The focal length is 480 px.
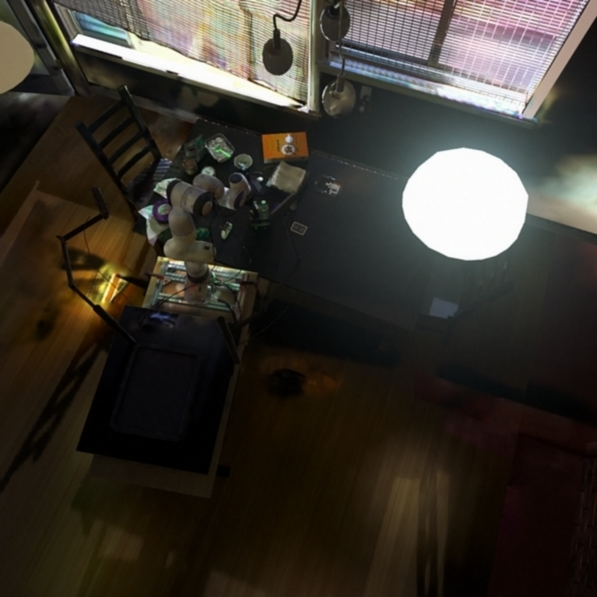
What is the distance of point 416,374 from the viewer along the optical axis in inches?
131.34

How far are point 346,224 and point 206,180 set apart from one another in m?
1.071

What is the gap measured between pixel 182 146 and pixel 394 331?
183.5 centimetres

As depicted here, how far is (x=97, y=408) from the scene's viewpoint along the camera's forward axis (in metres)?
2.417

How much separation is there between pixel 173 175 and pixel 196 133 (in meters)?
0.363

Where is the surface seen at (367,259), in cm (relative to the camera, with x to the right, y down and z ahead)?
(40.9, -23.1, 284.6)

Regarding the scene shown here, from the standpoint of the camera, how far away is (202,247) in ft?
7.620

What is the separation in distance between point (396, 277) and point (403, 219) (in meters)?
0.403

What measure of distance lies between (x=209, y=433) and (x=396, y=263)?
1428 mm

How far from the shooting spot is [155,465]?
2.319 m

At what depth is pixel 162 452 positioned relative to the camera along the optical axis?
233.8 cm

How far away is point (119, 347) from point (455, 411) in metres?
2.201

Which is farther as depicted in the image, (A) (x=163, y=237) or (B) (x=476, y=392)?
(B) (x=476, y=392)

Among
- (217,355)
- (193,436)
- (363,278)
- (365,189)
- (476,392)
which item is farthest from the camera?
(476,392)

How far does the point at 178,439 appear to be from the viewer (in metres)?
2.140

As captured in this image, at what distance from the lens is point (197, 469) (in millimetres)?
2310

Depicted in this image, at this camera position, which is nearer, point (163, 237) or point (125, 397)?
point (125, 397)

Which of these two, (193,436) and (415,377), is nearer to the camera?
(193,436)

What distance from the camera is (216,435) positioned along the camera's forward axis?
7.787ft

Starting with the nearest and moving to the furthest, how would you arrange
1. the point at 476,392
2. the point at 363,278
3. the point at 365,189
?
the point at 363,278 < the point at 365,189 < the point at 476,392

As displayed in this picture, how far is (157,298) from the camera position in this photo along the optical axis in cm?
264.1

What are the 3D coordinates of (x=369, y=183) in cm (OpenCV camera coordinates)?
(45.8, -73.8, 305.9)

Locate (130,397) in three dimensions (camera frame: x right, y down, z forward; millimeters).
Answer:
(-781, 459, 2216)
